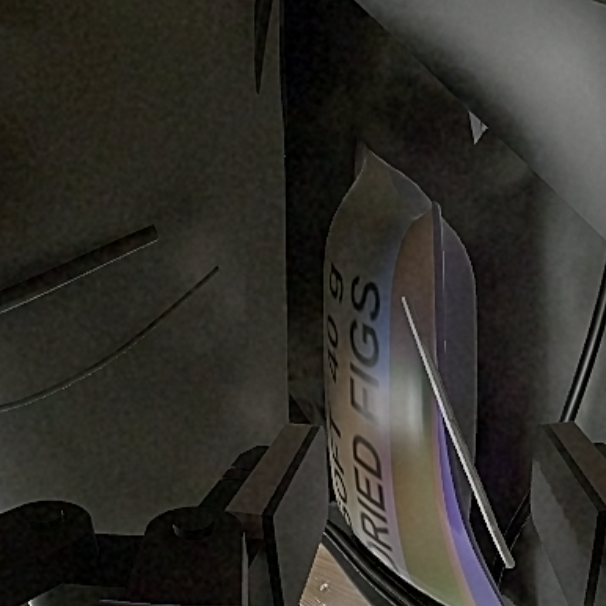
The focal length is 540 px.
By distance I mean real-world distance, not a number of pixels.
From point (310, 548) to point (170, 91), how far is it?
0.348 feet

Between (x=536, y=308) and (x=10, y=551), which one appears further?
(x=536, y=308)

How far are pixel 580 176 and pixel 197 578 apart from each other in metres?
0.114

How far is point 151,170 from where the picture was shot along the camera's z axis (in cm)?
12.6

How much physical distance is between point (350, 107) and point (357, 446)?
0.590 feet

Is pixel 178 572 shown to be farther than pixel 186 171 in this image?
No

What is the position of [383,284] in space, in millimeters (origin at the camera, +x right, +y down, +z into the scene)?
(28, -6, 183)

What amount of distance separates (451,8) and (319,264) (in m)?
0.224

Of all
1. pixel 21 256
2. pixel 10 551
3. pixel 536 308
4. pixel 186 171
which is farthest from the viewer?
pixel 536 308

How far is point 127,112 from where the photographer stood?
0.390 ft

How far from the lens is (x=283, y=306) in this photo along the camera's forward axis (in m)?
0.188

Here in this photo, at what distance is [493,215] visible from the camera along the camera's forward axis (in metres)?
0.207

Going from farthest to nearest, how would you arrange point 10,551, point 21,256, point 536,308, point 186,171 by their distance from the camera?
point 536,308
point 186,171
point 21,256
point 10,551

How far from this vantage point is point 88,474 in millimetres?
148

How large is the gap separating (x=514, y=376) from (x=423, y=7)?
0.448ft

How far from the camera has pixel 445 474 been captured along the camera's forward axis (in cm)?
16.4

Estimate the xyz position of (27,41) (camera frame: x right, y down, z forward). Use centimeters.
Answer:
(-6.4, -5.2, 9.9)

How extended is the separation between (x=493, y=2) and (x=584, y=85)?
30mm

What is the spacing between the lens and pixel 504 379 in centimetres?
20.0

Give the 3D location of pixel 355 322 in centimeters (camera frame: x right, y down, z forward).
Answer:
(1.9, 0.7, 19.3)

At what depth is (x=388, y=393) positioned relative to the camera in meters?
0.184

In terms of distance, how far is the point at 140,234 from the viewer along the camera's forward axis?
0.129m
